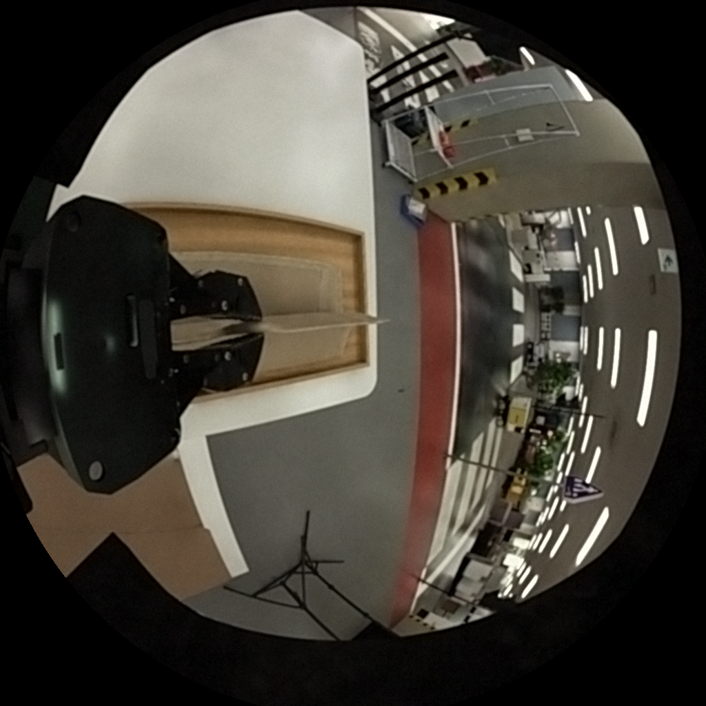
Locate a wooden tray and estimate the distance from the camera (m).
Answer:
[280, 241], 0.351 m

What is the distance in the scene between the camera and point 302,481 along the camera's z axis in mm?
1352

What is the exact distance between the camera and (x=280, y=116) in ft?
1.02

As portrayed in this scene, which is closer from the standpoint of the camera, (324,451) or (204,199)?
(204,199)

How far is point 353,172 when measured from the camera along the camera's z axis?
17.44 inches

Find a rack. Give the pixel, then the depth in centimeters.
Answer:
[440,148], 133.2 centimeters

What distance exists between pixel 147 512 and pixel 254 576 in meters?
0.87

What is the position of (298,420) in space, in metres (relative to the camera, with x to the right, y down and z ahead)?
(-0.300, 0.368, 1.320)

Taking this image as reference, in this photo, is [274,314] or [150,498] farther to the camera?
[150,498]

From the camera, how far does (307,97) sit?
335 mm

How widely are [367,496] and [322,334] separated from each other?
6.030 feet

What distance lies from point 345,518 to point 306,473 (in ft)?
2.08

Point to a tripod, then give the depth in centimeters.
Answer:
(294, 596), 101.7 centimeters

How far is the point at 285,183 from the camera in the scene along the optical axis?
34.7 cm

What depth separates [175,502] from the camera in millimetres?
830

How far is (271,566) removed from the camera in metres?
1.19

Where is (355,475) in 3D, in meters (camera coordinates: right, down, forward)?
(0.017, 0.883, 1.669)

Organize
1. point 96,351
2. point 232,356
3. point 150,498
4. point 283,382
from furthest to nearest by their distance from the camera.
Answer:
point 150,498, point 283,382, point 232,356, point 96,351

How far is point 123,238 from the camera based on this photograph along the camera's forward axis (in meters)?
0.04

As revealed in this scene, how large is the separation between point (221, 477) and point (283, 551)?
0.77m
